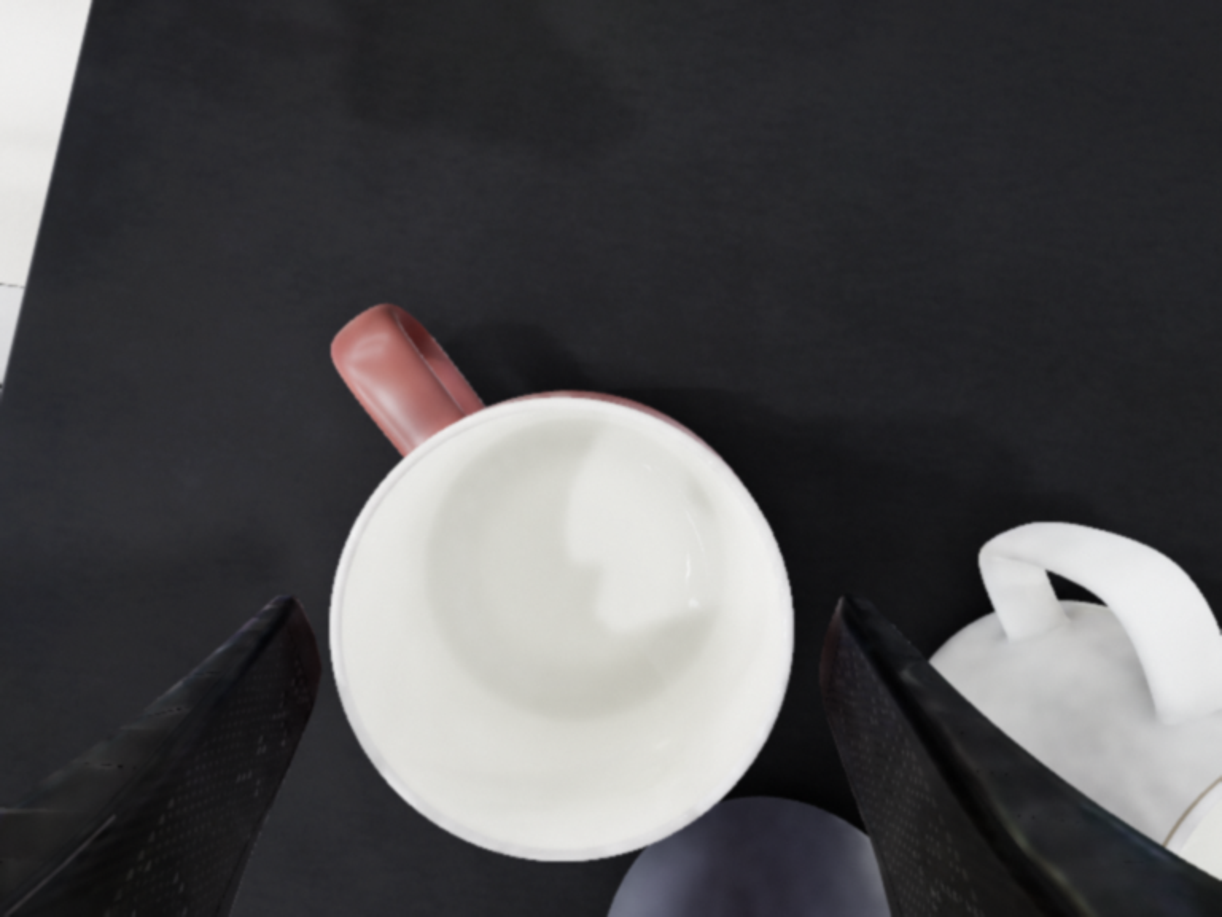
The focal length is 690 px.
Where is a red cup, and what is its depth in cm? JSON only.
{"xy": [589, 554], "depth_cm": 20.1}
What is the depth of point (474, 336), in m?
0.207
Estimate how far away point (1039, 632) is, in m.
0.177
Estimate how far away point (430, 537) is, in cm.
19.1
